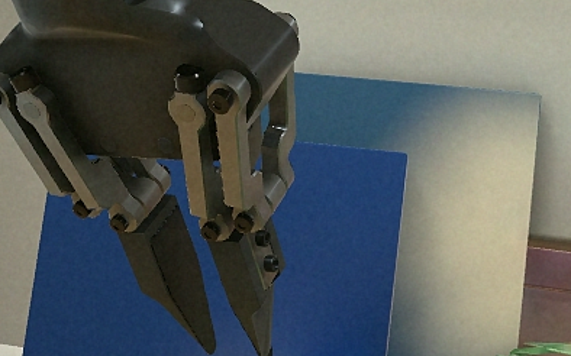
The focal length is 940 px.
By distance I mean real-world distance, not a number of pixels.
* **dist pixel (92,84) to pixel (260,206):** 5.7 centimeters
* **closer to viewer pixel (260,206) vs pixel (416,18):** Pixel (260,206)
* **closest between pixel (70,3) and pixel (35,143):** Pixel (70,3)
